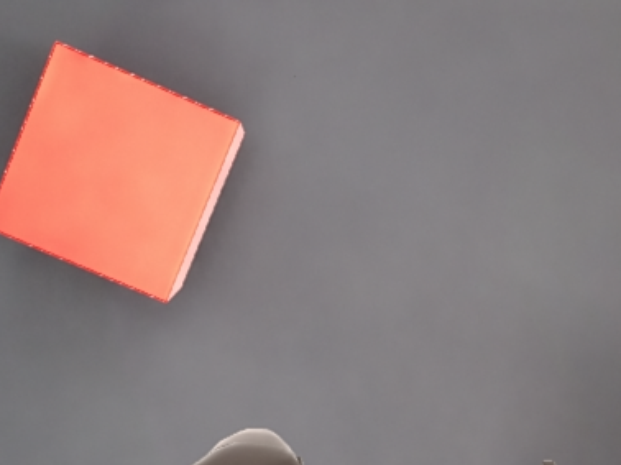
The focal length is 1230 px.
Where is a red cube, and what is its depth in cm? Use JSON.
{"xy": [138, 170], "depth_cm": 18.5}
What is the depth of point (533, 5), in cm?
21.2
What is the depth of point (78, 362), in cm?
21.9
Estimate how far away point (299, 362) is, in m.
0.220
